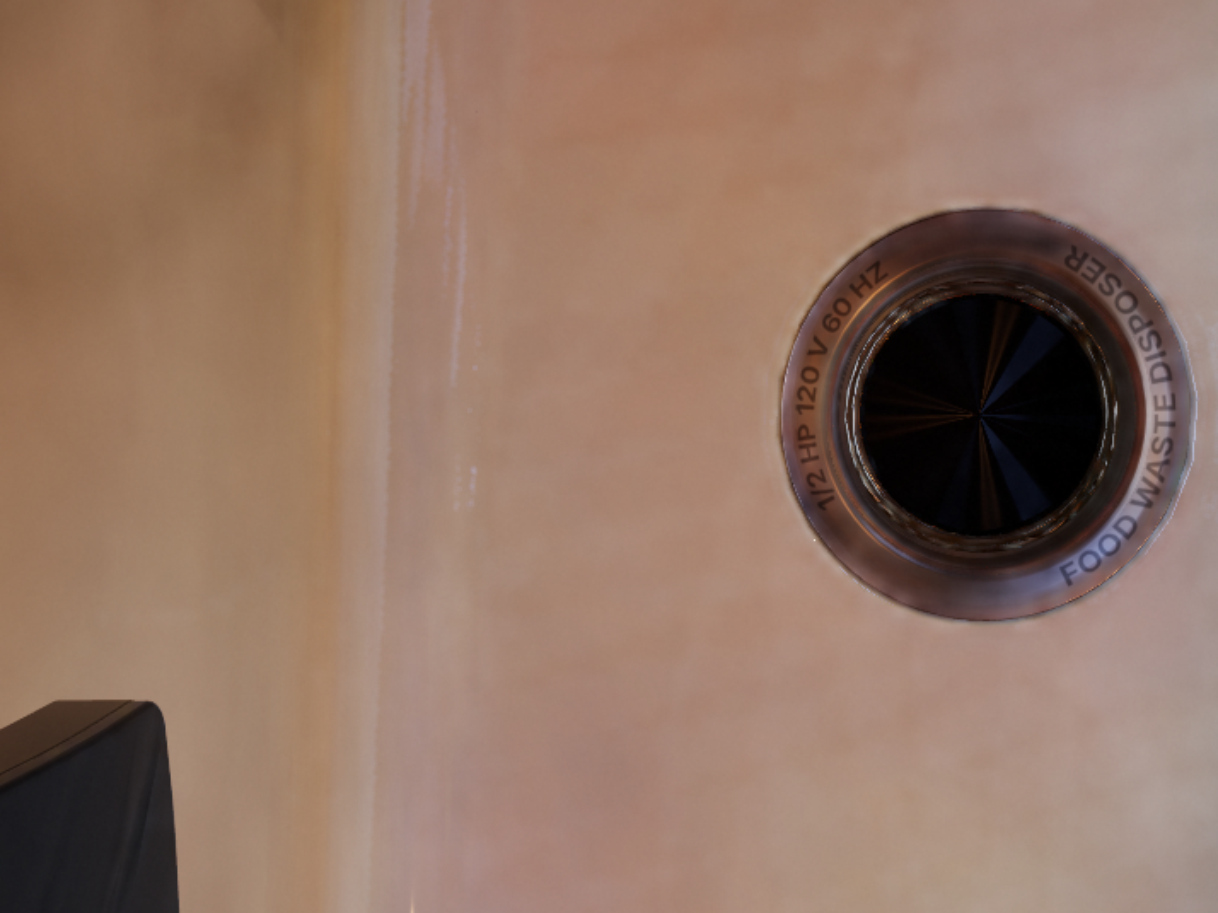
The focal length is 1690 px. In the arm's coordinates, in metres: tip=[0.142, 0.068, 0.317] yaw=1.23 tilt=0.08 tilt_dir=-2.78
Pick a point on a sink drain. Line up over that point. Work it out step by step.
Sink drain: pixel (1061, 415)
Where the gripper would land: (898, 489)
Offset right in the picture ~ 0.050 m
Offset up in the picture ~ 0.022 m
Picture right, in the arm's axes = (cos(yaw), sin(yaw)) = (cos(1.23), sin(1.23)) = (0.334, 0.942)
Picture up, in the arm's axes = (-sin(yaw), cos(yaw)) = (-0.942, 0.334)
Move = offset right * picture right + offset up * picture up = 0.050 * (0.334, 0.942) + 0.022 * (-0.942, 0.334) = (-0.004, 0.054) m
New position = tip + move = (0.142, 0.068) + (-0.004, 0.054) = (0.138, 0.122) m
Distance to move = sqrt((-0.004)**2 + 0.054**2) = 0.054 m
Lined up to begin with (within 0.02 m)? 0.054 >= 0.02, so no
